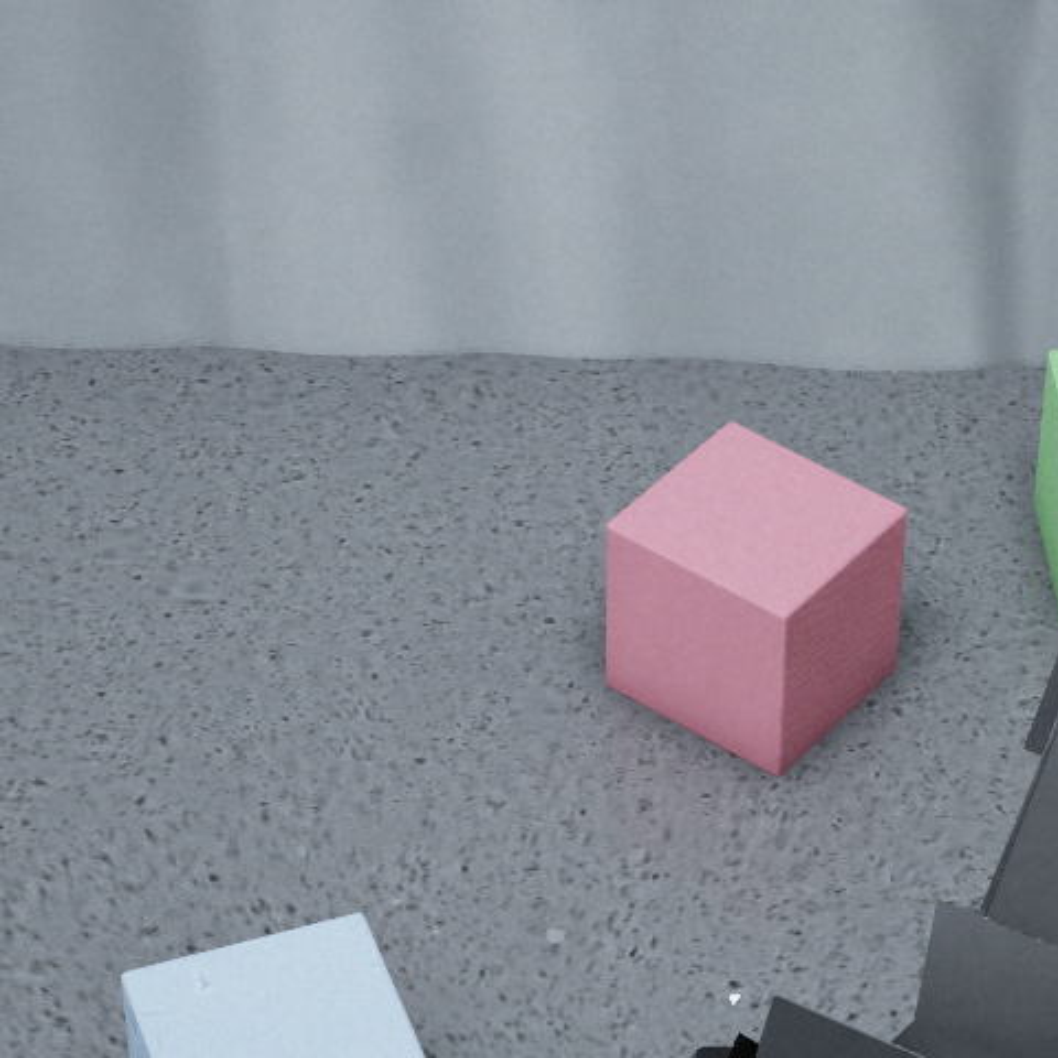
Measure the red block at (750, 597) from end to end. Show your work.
Real span ≈ 7.4 cm
Edges: (685, 728), (817, 464)
Span in pixels = √((817 - 685)² + (728 - 464)²) = 295 px
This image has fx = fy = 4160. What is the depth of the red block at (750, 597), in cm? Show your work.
Depth = focal length × real span / span in pixels = 4160 × 7.4 / 295 = 104.4 cm
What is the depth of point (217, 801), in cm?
102.6
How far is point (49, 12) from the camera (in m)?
1.086
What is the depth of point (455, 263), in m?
1.141
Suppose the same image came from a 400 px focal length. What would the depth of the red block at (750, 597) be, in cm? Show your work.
Depth = focal length × real span / span in pixels = 400 × 7.4 / 295 = 10.0 cm
